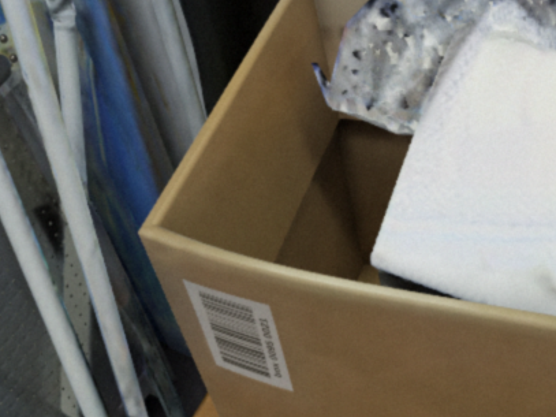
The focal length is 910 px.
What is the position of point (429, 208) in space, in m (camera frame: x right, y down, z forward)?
(0.076, 0.000, 0.457)

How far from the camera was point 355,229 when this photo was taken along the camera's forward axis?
804 mm

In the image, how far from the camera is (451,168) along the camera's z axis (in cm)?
46.8

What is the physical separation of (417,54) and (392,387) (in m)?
0.190

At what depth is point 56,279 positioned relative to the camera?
1405 millimetres

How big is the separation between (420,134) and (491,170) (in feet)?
0.143

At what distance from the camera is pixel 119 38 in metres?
1.287

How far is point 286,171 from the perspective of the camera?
62.1 centimetres

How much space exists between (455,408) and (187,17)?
24.05 inches

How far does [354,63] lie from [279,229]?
0.423ft

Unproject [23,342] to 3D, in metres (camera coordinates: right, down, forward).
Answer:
(-0.386, 0.204, 1.375)

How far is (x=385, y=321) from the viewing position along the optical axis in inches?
16.78

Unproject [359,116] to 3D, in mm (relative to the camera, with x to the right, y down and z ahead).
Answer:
(50, -56, 564)

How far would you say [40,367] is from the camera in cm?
141.7

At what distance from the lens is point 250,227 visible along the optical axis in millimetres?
576

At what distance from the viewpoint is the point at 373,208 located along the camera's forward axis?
2.559 ft
